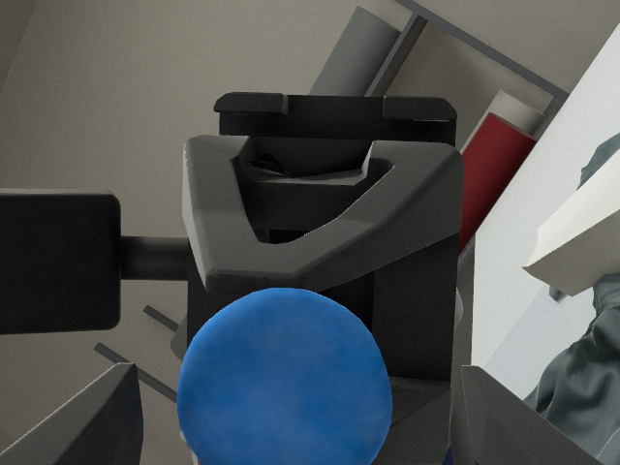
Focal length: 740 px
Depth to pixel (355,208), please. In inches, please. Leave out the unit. 5.6
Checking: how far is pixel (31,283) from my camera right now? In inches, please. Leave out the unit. 8.4
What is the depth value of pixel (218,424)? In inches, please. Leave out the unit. 4.3
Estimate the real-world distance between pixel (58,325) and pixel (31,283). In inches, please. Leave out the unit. 0.6
